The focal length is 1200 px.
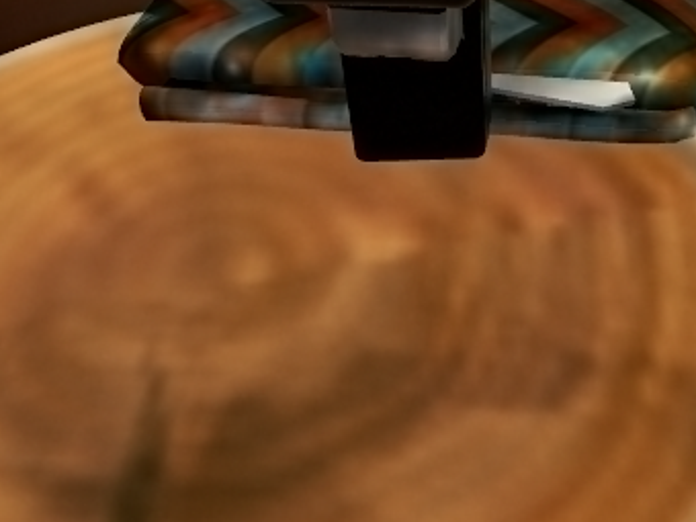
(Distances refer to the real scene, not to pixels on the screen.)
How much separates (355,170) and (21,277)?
0.106 metres

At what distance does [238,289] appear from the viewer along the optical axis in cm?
35.6

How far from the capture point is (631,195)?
0.367m

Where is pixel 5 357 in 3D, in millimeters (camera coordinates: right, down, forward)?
(-95, 27, 348)

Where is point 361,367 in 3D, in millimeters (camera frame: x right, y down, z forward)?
(4, 29, 328)

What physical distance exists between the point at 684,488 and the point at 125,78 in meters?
0.255

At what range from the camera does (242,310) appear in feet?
1.146

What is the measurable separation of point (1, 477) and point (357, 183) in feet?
0.450

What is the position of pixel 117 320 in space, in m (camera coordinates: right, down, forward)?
(-0.065, 0.017, 0.353)

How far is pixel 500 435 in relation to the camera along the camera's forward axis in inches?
12.12

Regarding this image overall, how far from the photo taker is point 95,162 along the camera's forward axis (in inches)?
16.05

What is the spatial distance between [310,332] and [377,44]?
0.183 metres

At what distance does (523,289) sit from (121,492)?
12.2 centimetres

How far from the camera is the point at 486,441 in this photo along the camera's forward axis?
1.008 feet

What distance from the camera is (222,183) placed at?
1.284 ft

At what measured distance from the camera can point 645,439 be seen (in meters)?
0.303

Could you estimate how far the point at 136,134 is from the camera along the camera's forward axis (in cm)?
41.7

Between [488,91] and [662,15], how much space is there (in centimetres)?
3.4
